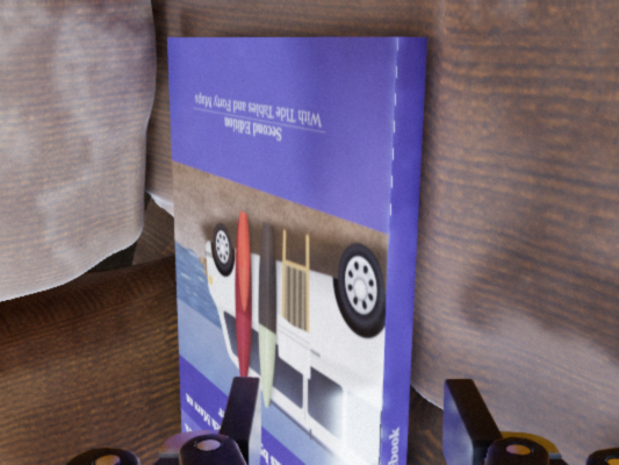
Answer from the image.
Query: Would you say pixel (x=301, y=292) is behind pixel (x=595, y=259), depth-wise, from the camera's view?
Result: yes
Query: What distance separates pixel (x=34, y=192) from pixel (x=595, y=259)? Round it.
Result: 23 cm
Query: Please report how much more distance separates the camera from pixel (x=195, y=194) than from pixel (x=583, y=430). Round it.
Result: 11 cm
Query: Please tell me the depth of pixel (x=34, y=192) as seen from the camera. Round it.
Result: 31 cm
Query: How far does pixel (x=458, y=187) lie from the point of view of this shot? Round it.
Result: 19 cm
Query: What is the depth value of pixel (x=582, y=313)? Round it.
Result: 17 cm
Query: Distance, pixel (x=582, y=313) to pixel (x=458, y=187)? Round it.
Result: 4 cm
